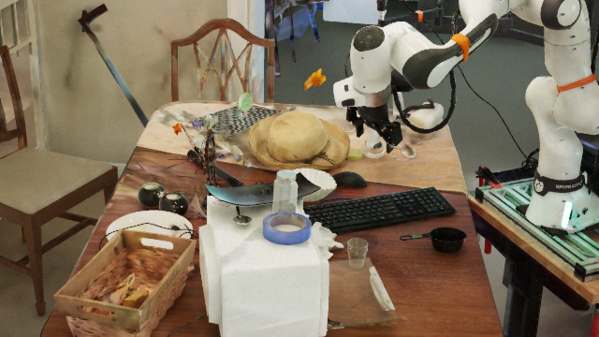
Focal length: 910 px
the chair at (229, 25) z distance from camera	12ft
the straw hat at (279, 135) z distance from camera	9ft
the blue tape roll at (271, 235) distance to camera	6ft
